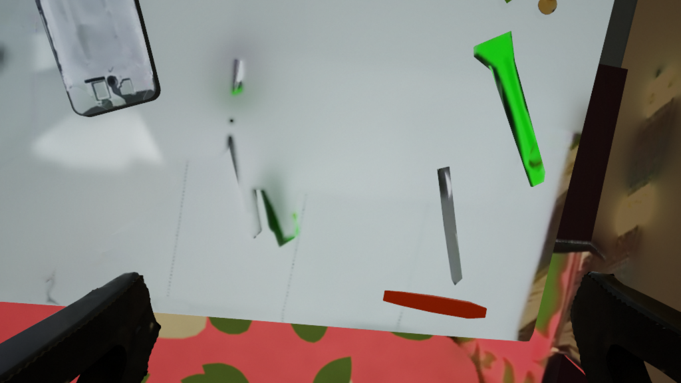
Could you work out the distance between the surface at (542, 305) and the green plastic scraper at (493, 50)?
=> About 36.2 cm.
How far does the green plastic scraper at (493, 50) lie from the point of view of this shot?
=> About 30.9 cm.
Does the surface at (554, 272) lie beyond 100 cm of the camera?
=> No.
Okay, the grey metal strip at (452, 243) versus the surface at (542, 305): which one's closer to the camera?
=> The grey metal strip at (452, 243).
